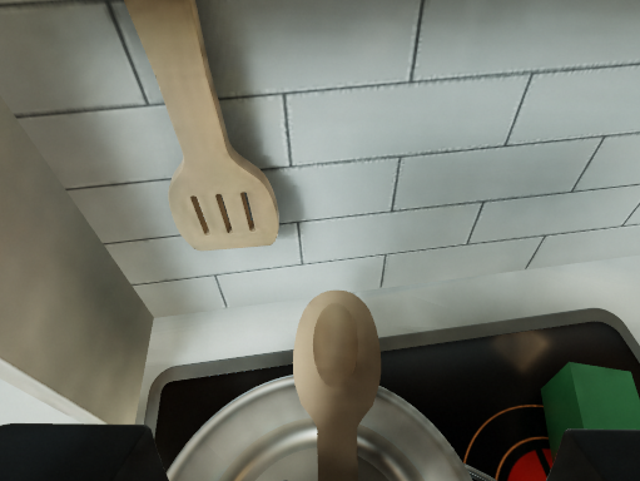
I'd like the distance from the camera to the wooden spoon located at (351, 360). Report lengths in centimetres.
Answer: 17.2 cm
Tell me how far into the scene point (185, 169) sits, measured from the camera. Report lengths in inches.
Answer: 5.7 in
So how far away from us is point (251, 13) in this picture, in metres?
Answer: 0.125 m
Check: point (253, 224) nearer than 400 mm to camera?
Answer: yes
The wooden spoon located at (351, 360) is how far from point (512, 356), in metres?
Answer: 0.116 m
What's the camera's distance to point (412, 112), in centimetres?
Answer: 16.1 cm
